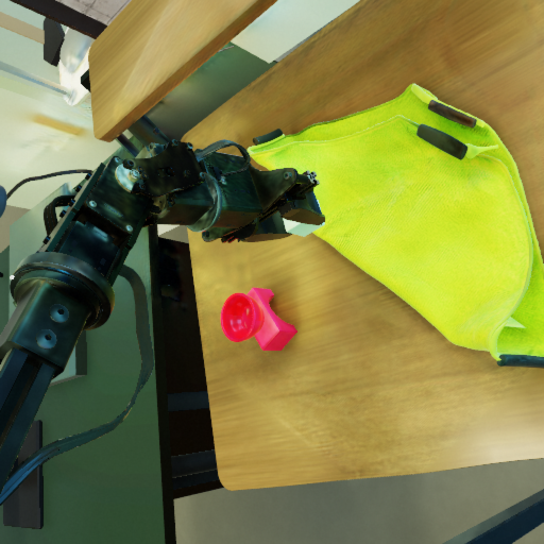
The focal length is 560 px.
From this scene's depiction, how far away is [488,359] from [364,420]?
124mm

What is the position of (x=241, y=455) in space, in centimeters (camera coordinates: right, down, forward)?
(-3.2, 19.2, 58.5)

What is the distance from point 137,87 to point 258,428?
1.209 ft

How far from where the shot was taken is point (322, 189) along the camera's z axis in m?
0.523

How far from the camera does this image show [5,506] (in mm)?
1114

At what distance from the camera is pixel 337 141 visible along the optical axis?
0.524 metres

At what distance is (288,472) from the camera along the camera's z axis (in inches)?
21.27

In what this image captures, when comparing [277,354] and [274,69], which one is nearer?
[277,354]

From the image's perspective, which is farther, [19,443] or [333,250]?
[333,250]

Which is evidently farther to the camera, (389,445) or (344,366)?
(344,366)

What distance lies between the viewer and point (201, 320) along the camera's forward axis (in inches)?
25.70

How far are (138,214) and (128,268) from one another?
0.038m

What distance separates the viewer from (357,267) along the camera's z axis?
1.676ft

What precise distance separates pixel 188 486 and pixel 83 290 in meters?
0.736

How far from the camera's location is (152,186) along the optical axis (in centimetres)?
31.4

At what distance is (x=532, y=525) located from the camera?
73.9 cm

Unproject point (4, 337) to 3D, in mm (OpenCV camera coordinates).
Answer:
(-111, 27, 232)
